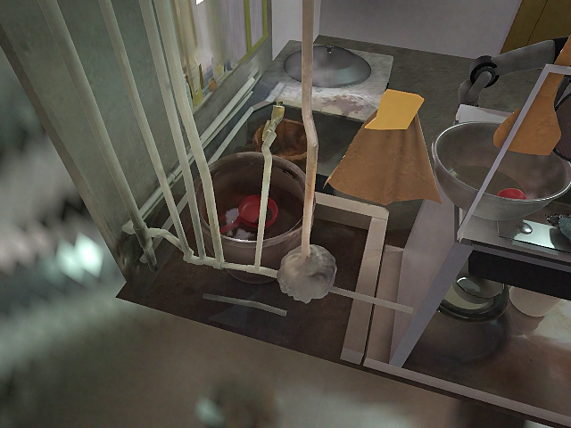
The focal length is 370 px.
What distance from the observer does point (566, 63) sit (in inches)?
21.24

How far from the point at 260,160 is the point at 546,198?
3.626ft

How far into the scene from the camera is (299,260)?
1.169m

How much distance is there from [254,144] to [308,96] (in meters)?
1.303

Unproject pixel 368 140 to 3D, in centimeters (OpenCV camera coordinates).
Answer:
(17.4, -15.5, 77.9)

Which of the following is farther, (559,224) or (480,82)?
(480,82)

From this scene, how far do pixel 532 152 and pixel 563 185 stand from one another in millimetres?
209

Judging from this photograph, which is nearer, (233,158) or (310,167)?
(310,167)

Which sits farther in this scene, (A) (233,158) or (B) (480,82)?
(A) (233,158)

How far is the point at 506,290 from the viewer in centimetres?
141.4

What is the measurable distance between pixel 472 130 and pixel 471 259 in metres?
0.359

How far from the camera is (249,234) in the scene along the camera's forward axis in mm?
1518

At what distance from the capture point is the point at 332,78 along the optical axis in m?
2.280

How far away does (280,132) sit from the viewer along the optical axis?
220.4cm

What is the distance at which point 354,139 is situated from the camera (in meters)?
0.776

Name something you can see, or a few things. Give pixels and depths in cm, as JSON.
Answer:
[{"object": "red scoop", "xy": [248, 211], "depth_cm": 159.5}, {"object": "brown hanging cloth", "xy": [388, 161], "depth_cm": 80.1}, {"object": "mop", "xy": [304, 263], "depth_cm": 114.9}]

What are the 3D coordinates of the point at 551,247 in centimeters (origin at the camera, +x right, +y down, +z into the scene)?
(58.7, 7.4, 79.8)

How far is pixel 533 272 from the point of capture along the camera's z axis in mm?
950
